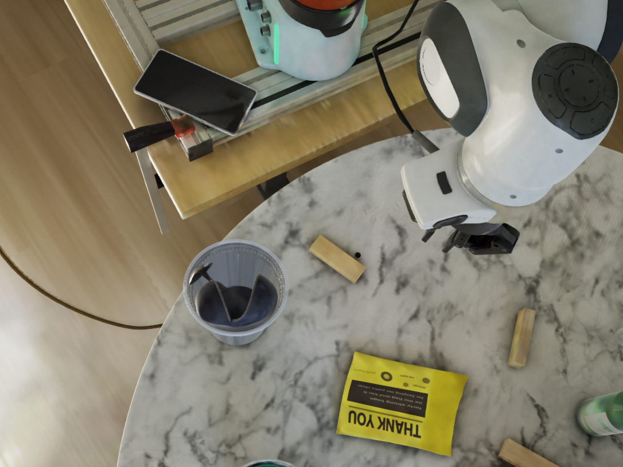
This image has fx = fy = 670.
Measured from the camera, the yellow flat package at (383,395) is 83.4 cm away.
From where the picture was taken, the phone at (166,75) is about 96.8 cm away.
Relative to pixel (550,120), pixel (159,440) is further back by 32.3 cm.
The camera is separated from the wooden block at (350,264) by 89.2 cm.
Relative to the camera, pixel (397,227) sits at a depth of 93.4 cm.
The z-distance from the camera to pixel (567,246) is 94.8 cm.
